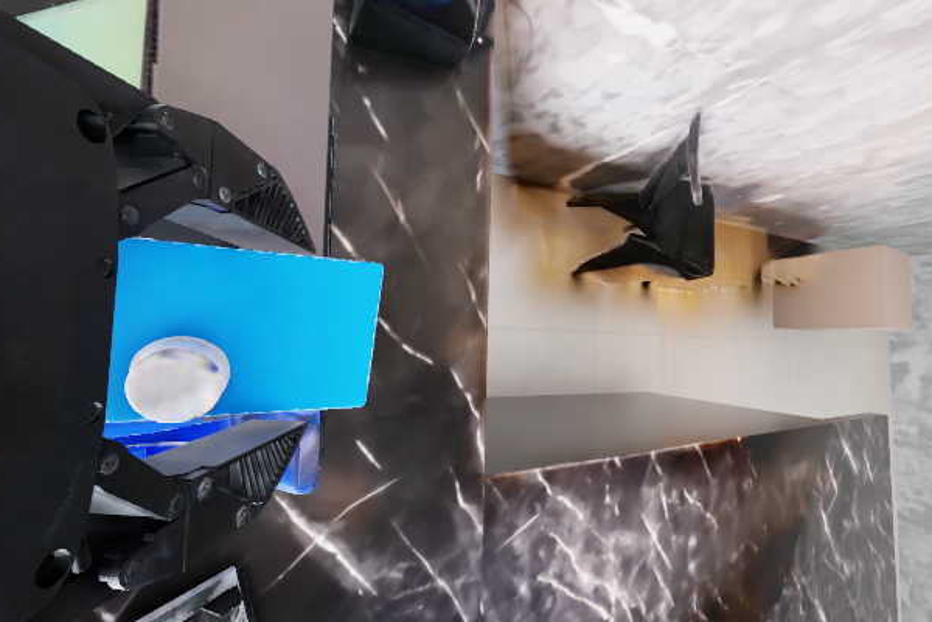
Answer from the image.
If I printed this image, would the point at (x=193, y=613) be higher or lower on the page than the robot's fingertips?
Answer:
In the image, the point at (x=193, y=613) appears lower than the robot's fingertips.
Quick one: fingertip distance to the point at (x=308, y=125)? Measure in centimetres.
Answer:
Around 14.2 centimetres, I'd say.
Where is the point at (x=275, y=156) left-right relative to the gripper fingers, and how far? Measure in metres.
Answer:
Approximately 0.025 metres left.
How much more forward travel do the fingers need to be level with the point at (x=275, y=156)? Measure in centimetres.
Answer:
2.3 centimetres forward.
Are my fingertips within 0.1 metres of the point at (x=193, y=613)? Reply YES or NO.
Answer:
NO.
